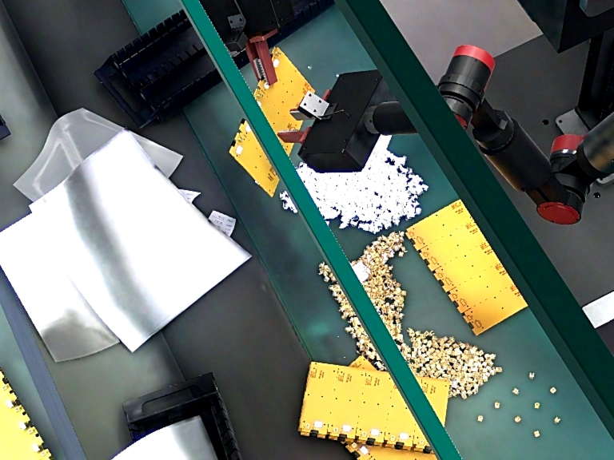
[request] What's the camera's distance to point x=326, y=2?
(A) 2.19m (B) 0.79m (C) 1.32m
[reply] (A)
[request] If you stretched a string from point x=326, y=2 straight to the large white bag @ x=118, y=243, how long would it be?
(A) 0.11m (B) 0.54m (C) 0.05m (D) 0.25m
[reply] (B)
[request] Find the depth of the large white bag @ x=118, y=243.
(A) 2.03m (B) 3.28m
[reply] (A)
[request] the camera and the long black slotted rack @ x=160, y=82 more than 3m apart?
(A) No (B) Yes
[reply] (A)
